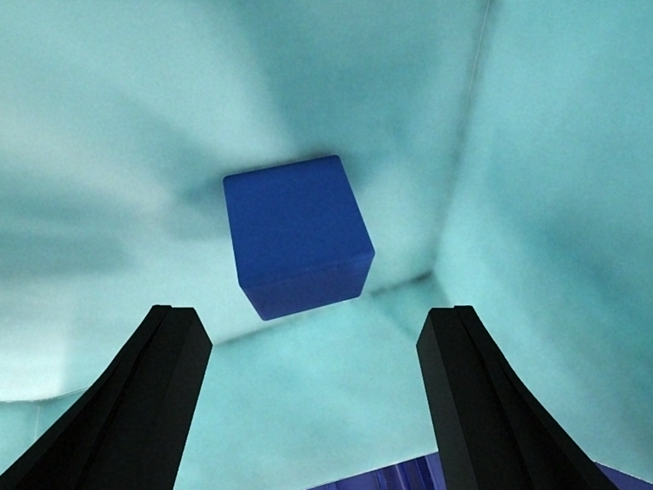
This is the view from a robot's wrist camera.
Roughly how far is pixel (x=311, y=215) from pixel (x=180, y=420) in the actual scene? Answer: 6.3 cm.
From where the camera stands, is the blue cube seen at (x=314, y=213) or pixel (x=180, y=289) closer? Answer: The blue cube seen at (x=314, y=213).
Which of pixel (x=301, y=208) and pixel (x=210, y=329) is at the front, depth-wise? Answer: Pixel (x=301, y=208).
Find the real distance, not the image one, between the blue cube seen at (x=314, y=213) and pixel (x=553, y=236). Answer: 5.9 cm.
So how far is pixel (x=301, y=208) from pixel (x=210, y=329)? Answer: 15.1 cm.
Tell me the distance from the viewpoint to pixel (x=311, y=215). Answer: 8.3 cm.
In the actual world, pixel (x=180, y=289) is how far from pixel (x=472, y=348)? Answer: 11.9 cm.
